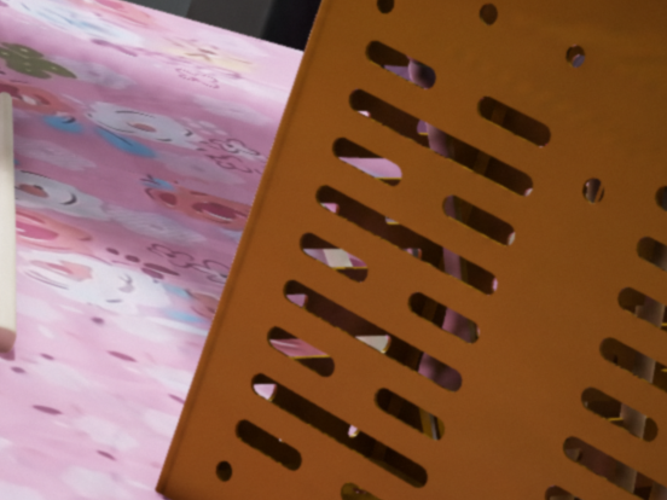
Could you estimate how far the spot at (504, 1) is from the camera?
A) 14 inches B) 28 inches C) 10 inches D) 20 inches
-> B
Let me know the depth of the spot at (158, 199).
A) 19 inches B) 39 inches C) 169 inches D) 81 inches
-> B
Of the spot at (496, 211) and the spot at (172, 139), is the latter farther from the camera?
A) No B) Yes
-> B
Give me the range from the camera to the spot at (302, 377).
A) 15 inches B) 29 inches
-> B
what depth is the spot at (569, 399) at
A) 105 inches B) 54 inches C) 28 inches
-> C
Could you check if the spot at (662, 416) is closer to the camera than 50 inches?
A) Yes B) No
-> A
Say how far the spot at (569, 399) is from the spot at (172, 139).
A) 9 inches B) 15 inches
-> B
